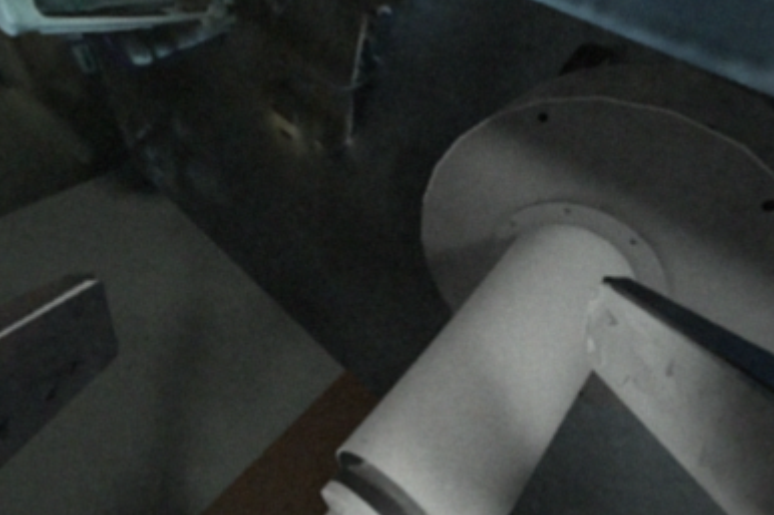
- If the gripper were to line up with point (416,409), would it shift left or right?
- right
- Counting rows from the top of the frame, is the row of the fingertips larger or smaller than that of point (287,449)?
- smaller
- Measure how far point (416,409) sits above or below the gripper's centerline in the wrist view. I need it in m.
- 0.223 m down
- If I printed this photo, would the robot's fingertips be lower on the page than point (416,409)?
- no
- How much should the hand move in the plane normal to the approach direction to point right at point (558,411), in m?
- 0.203 m right / 0.250 m down
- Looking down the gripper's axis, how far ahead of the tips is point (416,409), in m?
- about 0.244 m
